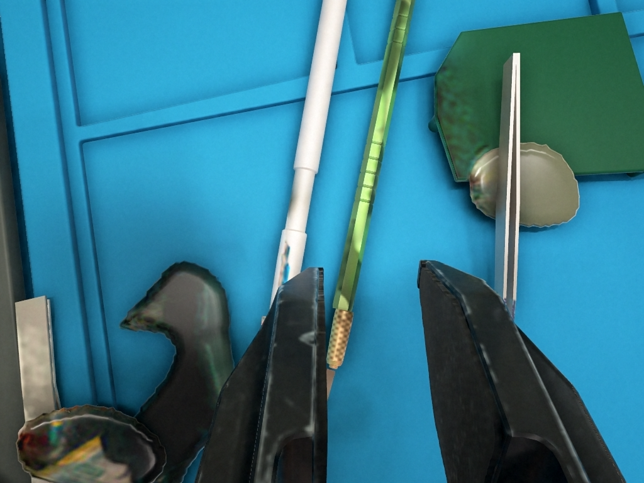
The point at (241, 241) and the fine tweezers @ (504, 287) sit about 9 centimeters from each other.
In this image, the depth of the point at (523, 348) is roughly 7 centimeters.
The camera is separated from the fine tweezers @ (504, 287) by 16 centimeters.
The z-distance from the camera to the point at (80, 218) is 16 centimeters.
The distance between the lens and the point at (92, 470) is 15 centimeters.
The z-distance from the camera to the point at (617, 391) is 17 centimeters.
